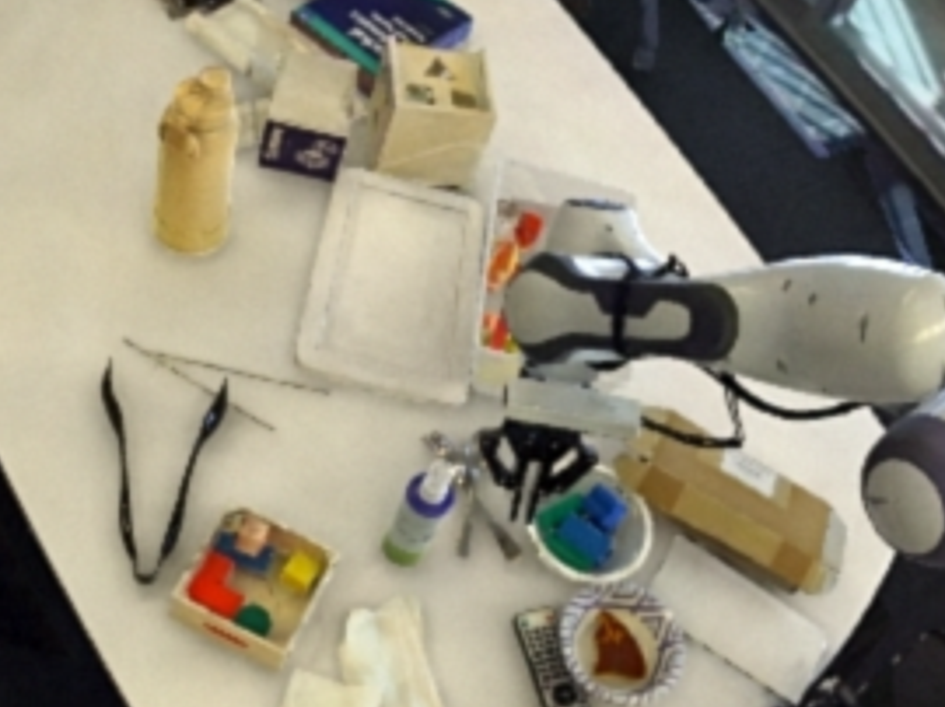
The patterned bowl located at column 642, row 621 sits 1.31 meters from the camera.
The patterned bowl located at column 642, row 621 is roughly 0.15 meters across.
